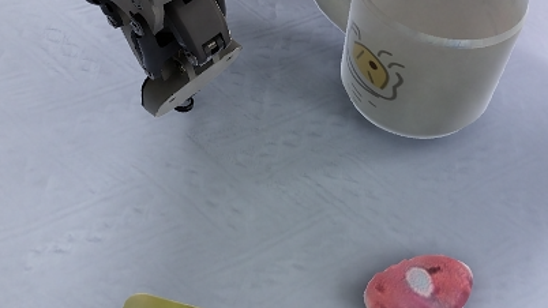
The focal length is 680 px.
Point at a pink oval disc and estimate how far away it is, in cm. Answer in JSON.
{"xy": [415, 289], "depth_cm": 35.5}
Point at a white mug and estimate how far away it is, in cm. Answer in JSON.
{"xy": [397, 59], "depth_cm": 37.8}
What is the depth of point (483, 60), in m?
0.378
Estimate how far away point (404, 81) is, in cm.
38.8
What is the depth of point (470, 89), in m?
0.397
